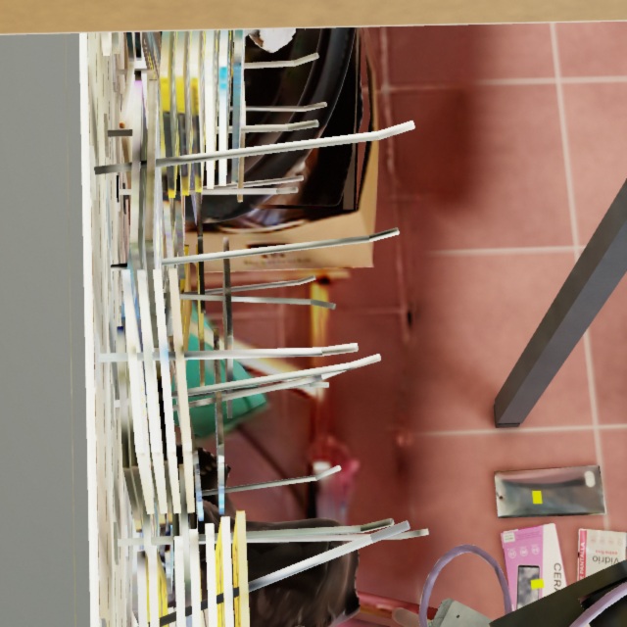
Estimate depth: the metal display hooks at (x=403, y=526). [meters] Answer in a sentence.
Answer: Its depth is about 0.86 m.
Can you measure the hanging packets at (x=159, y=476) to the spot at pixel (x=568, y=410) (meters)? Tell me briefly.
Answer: Looks like 2.09 m.
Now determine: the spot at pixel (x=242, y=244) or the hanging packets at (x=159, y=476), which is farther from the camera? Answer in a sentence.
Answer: It would be the spot at pixel (x=242, y=244).
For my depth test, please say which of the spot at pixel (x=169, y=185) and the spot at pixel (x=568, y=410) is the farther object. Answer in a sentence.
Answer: I think the spot at pixel (x=568, y=410).
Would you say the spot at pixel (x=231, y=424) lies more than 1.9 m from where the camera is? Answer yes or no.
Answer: yes
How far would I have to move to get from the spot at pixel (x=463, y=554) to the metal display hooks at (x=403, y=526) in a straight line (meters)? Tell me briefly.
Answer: 2.04 m
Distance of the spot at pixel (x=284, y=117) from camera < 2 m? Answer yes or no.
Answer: no
